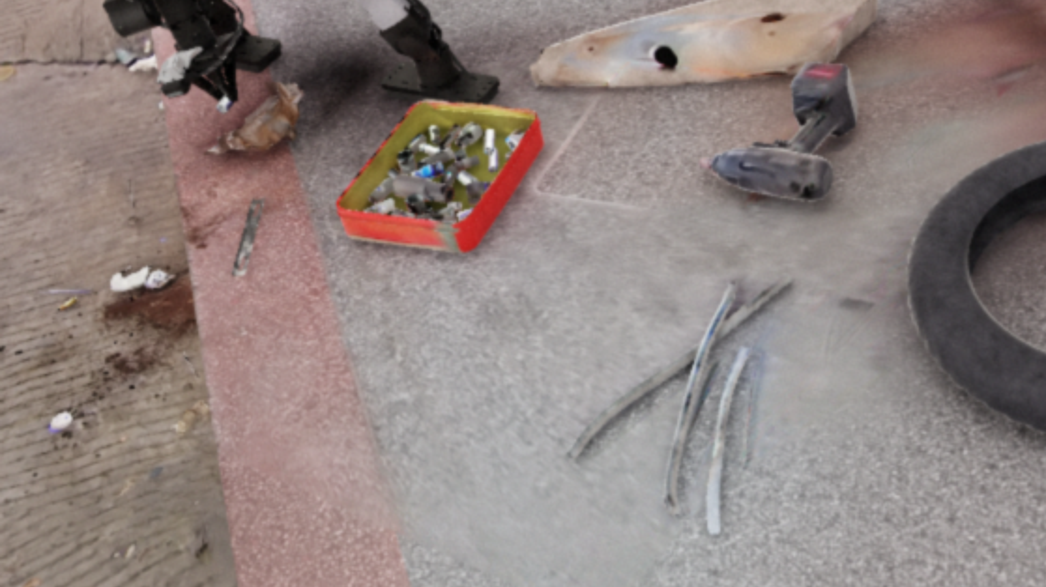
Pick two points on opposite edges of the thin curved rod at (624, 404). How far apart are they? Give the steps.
Physical size ≈ 22.9 cm
Opposite edges: (567, 452), (701, 341)
Size in pixels = √((701 − 567)² + (452 − 341)²) = 174 px
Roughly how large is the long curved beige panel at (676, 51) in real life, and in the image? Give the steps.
Physical size ≈ 57.2 cm
Opposite edges: (533, 80), (877, 11)
Size in pixels = √((877 − 533)² + (80 − 11)²) = 351 px
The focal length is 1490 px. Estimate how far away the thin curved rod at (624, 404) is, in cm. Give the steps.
Distance = focal length × physical size / size in pixels = 1490 × 22.9 / 174 = 196.1 cm
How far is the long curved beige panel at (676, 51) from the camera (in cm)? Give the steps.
Distance = focal length × physical size / size in pixels = 1490 × 57.2 / 351 = 242.8 cm
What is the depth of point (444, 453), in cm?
183.5
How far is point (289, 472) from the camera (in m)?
1.846
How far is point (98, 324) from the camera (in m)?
2.402
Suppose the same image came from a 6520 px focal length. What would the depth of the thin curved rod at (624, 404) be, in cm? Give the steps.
Distance = focal length × physical size / size in pixels = 6520 × 22.9 / 174 = 858.1 cm
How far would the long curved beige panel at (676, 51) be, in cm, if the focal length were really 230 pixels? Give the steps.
Distance = focal length × physical size / size in pixels = 230 × 57.2 / 351 = 37.5 cm
